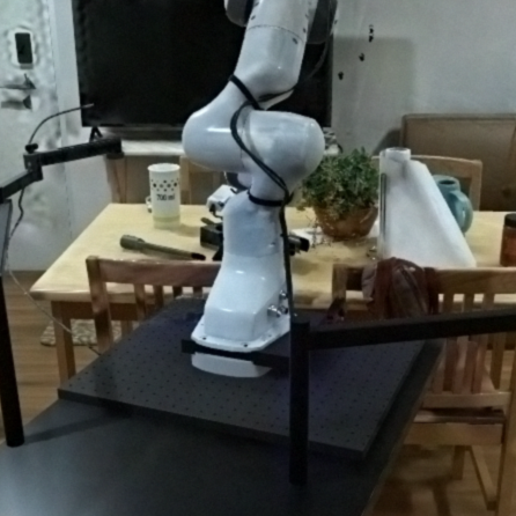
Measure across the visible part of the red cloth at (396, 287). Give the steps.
True size ≈ 16.1 cm
Edges: (362, 290), (437, 284)
Size in pixels = √((437 − 362)² + (290 − 284)²) = 75 px
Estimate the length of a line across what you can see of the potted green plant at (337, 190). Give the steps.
True size ≈ 22.7 cm
Edges: (332, 159), (347, 239)
Size in pixels = √((347 − 332)² + (239 − 159)²) = 81 px
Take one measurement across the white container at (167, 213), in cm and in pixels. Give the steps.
True size ≈ 19.5 cm
Edges: (163, 163), (165, 230)
Size in pixels = √((165 − 163)² + (230 − 163)²) = 67 px
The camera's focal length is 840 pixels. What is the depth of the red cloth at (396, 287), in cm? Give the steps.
Depth = focal length × true size / size in pixels = 840 × 16.1 / 75 = 180.3 cm
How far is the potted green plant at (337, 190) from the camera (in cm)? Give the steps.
Depth = focal length × true size / size in pixels = 840 × 22.7 / 81 = 235.4 cm
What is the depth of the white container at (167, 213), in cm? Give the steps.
Depth = focal length × true size / size in pixels = 840 × 19.5 / 67 = 244.5 cm
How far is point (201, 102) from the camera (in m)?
3.558
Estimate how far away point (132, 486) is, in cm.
121.5
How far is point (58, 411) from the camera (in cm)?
141.3
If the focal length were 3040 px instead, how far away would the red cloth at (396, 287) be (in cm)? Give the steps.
Depth = focal length × true size / size in pixels = 3040 × 16.1 / 75 = 652.6 cm
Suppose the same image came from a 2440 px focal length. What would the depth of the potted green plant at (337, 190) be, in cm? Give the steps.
Depth = focal length × true size / size in pixels = 2440 × 22.7 / 81 = 683.8 cm
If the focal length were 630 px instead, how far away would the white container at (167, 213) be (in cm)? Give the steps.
Depth = focal length × true size / size in pixels = 630 × 19.5 / 67 = 183.4 cm
